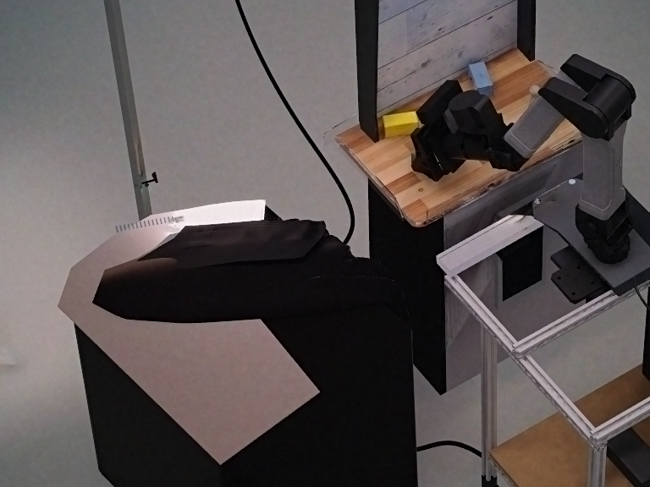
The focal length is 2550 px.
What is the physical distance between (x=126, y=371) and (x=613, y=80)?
0.94m

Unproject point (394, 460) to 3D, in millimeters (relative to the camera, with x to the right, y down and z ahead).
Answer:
(123, 382, 4477)

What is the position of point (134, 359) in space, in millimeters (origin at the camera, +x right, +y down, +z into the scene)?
(-316, 193, 4231)

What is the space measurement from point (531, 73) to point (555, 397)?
711mm

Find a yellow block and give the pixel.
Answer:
(397, 127)

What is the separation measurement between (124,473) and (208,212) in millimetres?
512

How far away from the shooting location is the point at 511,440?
14.692 ft

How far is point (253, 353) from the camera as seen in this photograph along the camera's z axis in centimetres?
422.7

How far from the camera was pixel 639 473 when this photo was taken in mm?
4375

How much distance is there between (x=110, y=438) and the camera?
4.52 m

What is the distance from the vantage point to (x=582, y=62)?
13.136 ft

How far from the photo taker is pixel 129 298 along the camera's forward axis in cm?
429.4

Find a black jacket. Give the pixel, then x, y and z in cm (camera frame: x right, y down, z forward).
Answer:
(298, 279), at (-4.5, 6.1, 429.1)

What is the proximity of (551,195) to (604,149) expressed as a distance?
0.32 m

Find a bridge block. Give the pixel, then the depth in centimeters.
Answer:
[485, 82], 449.0 centimeters

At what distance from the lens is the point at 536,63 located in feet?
14.94

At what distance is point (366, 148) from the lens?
4444 mm
